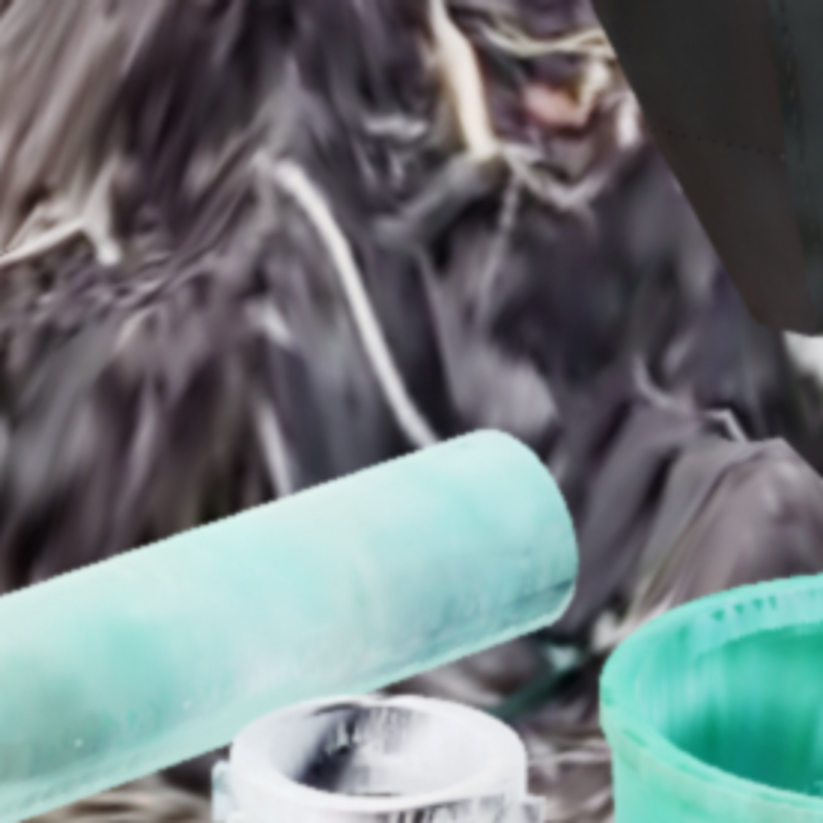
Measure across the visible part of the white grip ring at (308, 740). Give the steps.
True size ≈ 3.9 cm
Edge pixels: (215, 807), (524, 790)
Size in pixels = sqrt((524 - 215)^2 + (807 - 790)^2) = 309 px
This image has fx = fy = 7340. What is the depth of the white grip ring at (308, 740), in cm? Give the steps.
Depth = focal length * true size / size in pixels = 7340 * 3.9 / 309 = 92.6 cm
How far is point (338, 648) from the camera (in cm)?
89.5
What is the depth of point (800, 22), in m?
0.574
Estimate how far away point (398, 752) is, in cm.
89.1
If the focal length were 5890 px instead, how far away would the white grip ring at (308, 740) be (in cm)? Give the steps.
Depth = focal length * true size / size in pixels = 5890 * 3.9 / 309 = 74.3 cm
